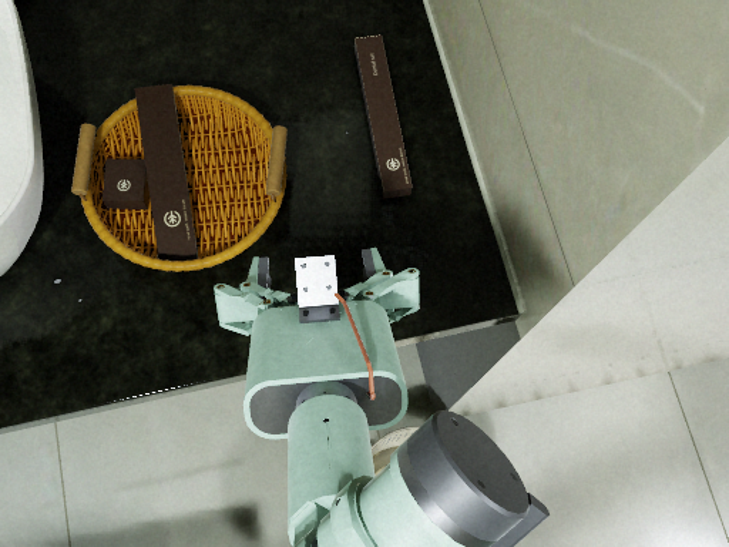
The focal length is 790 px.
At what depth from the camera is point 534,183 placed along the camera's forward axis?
70.5 cm

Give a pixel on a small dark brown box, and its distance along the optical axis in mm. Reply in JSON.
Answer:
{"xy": [134, 183], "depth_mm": 816}

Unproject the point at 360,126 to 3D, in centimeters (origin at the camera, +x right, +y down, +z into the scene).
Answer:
(-0.4, -16.5, 88.3)

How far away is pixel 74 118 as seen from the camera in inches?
34.34

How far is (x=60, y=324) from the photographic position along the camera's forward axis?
0.801 metres

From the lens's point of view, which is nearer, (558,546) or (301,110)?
(301,110)

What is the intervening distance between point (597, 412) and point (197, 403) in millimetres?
787

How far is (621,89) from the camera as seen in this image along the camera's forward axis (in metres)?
0.508

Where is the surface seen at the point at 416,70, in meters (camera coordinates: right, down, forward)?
(0.060, -0.233, 0.907)

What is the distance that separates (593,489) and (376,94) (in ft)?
3.232

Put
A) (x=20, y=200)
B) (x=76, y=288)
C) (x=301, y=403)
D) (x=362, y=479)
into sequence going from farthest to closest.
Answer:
(x=76, y=288), (x=20, y=200), (x=301, y=403), (x=362, y=479)

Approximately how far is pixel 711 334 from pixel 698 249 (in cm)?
61.0

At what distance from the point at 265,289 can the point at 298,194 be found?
28.7 cm

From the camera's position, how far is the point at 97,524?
146.3 centimetres

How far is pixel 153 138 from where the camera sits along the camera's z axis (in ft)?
2.680

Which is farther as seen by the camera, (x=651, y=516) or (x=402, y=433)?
(x=651, y=516)

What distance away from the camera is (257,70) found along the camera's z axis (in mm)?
899

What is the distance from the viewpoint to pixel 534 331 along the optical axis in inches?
32.32
